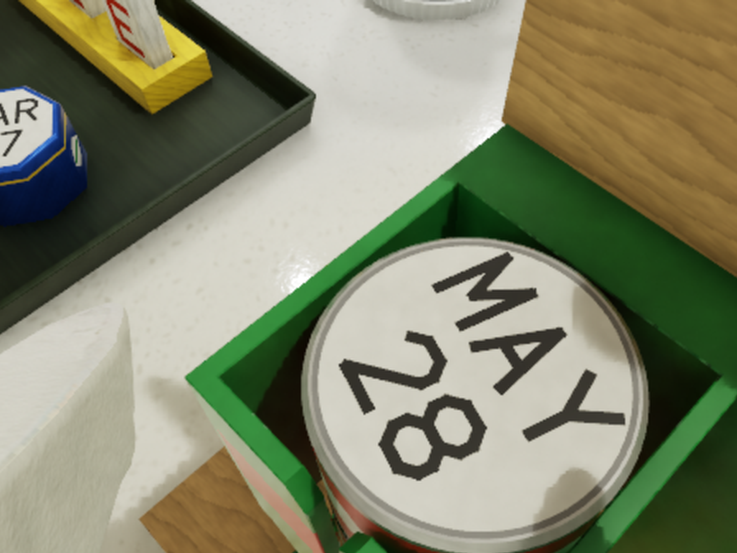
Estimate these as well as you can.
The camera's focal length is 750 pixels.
The yellow bar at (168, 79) right of the gripper?
=> no
Teleop here — fingers closer to point (581, 469) or point (328, 25)?
=> point (581, 469)
Point (181, 331): still ahead of the fingertips after they advance 50 cm in the direction they face?
=> no
How far away does the yellow bar sit from the point where this was shot (cm)? Number only.
=> 38
